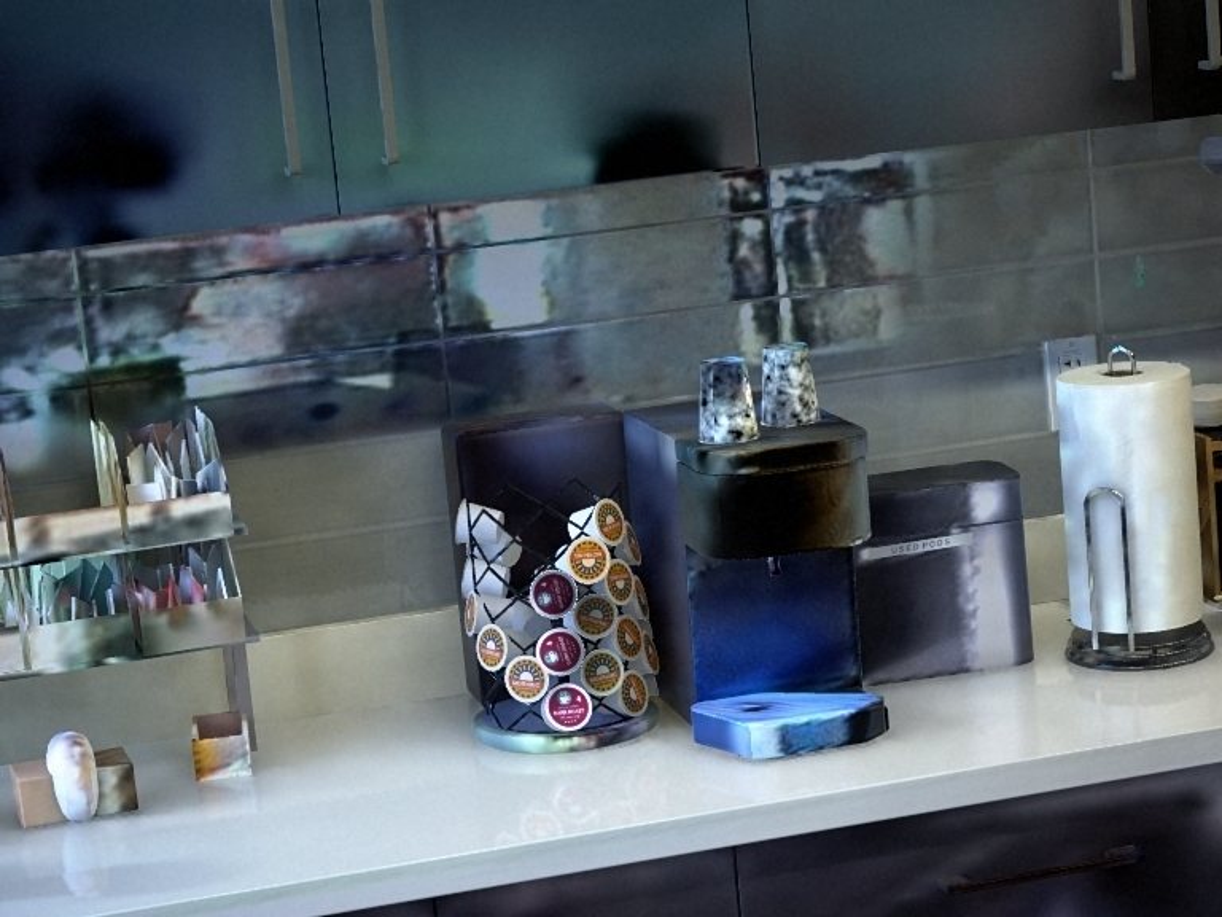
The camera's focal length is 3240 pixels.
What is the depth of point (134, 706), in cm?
365.1
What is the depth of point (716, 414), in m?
3.370
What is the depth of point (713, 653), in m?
3.463
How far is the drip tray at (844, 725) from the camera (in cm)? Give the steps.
Actual span ≈ 20.3 cm
Edge pixels: (694, 736), (885, 726)
Span in the image = √((885 - 694)² + (736 - 726)²) = 191 px
Distance from the camera = focal length × actual span / span in the image = 3240 × 20.3 / 191 = 344.4 cm
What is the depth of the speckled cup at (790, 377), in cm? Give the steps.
Actual span ≈ 9.0 cm
Edge pixels: (790, 342), (790, 426)
Span in the image = 426 - 342 = 84 px
Distance from the camera = focal length × actual span / span in the image = 3240 × 9.0 / 84 = 347.1 cm
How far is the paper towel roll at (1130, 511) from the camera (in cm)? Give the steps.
Actual span ≈ 30.4 cm
Edge pixels: (1122, 361), (1138, 633)
Span in the image = √((1138 - 1122)² + (633 - 361)²) = 272 px
Distance from the camera = focal length × actual span / span in the image = 3240 × 30.4 / 272 = 362.1 cm
